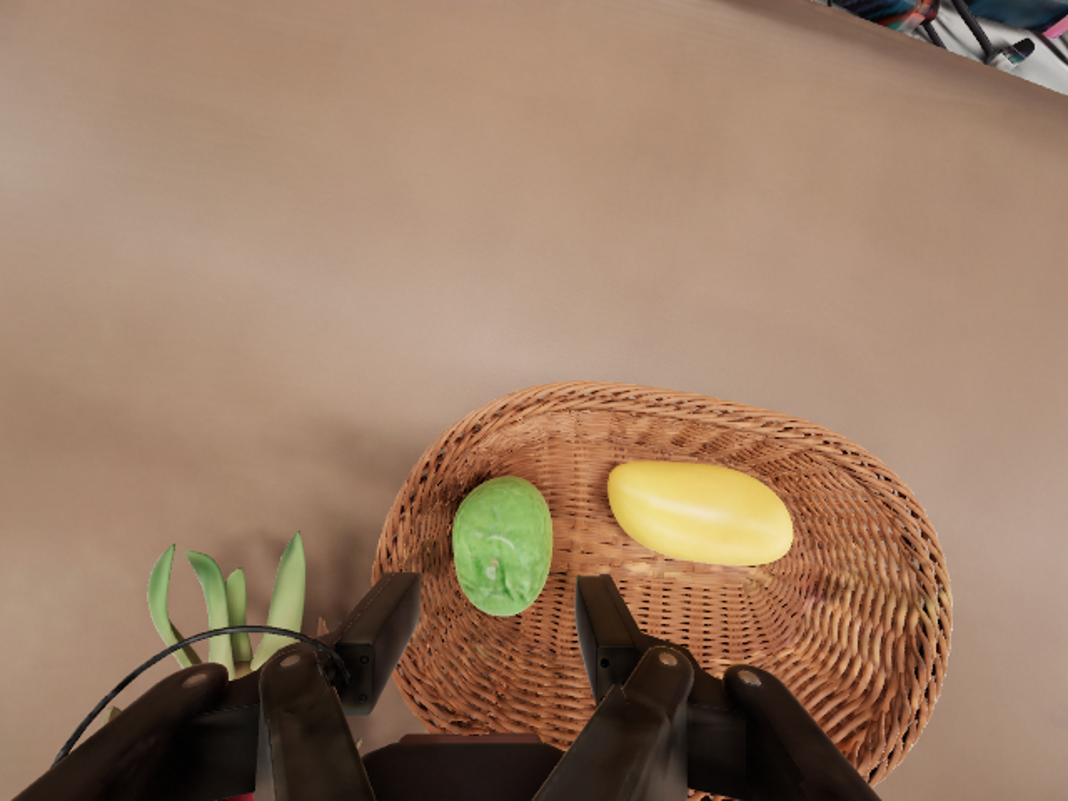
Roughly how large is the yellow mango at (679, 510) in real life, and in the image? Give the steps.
True size ≈ 11.2 cm
Opposite edges: (611, 504), (792, 522)
Size in the image = sqrt((792 - 611)^2 + (522 - 504)^2) = 182 px
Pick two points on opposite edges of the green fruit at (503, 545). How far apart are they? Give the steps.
True size ≈ 5.9 cm
Opposite edges: (452, 545), (552, 545)
Size in the image = 552 - 452 = 100 px
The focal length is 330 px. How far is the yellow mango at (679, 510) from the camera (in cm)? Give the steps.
Distance = focal length * true size / size in the image = 330 * 11.2 / 182 = 20.3 cm
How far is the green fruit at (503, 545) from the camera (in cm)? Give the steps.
Distance = focal length * true size / size in the image = 330 * 5.9 / 100 = 19.5 cm
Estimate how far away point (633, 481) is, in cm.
21.5
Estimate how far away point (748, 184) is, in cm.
28.7
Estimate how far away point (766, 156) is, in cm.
28.9
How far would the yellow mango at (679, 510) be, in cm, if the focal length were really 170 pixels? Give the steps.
Distance = focal length * true size / size in the image = 170 * 11.2 / 182 = 10.5 cm
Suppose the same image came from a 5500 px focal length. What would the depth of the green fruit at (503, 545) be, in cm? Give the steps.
Distance = focal length * true size / size in the image = 5500 * 5.9 / 100 = 324.5 cm
